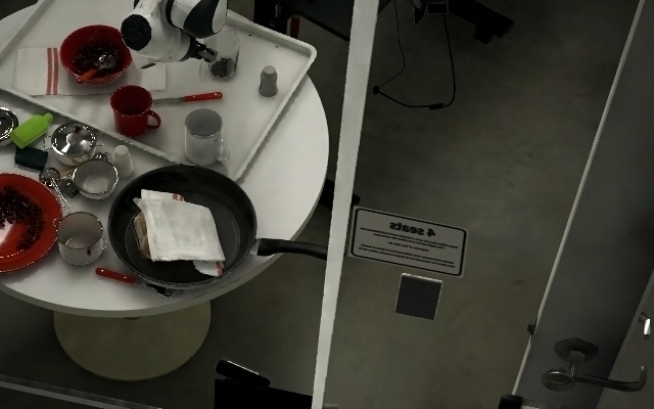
What's the length of the vector from the white cloth at pixel (185,223) to the small grey bottle at pixel (269,83)?
about 45cm

The red bowl at pixel (82,38) is how far from the camera?
about 363cm

What depth would a depth sensor at the camera report for the white mug at pixel (203,142)?
about 343cm

